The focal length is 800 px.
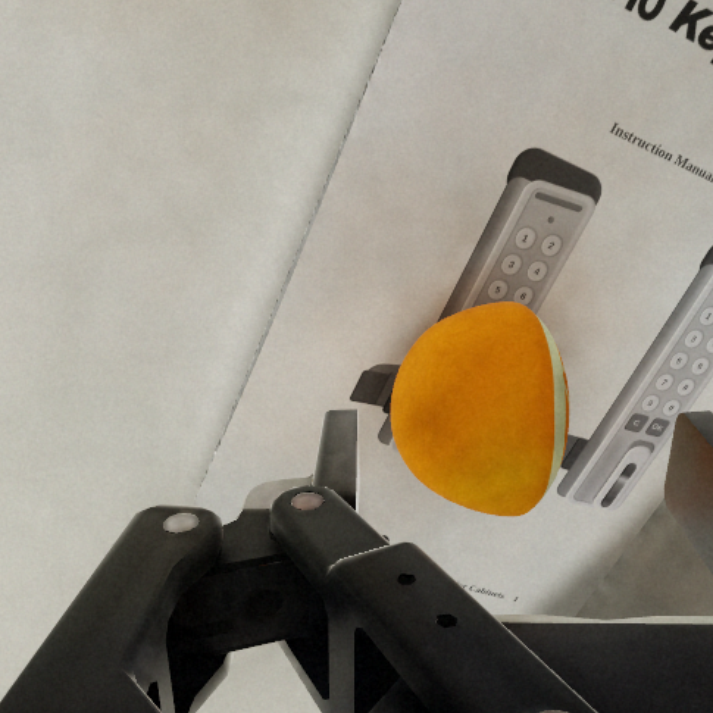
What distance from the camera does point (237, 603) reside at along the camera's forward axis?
115 mm

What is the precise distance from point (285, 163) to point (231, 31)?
0.032m

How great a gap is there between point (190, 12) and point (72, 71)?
0.030 m

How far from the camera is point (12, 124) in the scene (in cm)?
19.3

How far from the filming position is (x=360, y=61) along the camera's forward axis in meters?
0.198

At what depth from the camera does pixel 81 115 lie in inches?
7.66

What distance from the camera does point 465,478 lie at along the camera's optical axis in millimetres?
192

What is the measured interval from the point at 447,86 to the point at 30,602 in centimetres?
20.0

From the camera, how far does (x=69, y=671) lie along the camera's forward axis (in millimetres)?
85

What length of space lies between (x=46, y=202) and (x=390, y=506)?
0.434ft

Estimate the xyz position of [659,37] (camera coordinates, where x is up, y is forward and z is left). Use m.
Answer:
(0.076, 0.203, -0.074)

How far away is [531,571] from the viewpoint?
27.6 centimetres

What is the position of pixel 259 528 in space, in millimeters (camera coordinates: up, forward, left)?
(-27, 123, 15)

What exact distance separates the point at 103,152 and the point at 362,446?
0.107m

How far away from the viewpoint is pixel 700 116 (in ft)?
0.700

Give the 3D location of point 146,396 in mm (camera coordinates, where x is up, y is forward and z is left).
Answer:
(-12, 227, 60)

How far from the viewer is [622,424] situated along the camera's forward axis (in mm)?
253
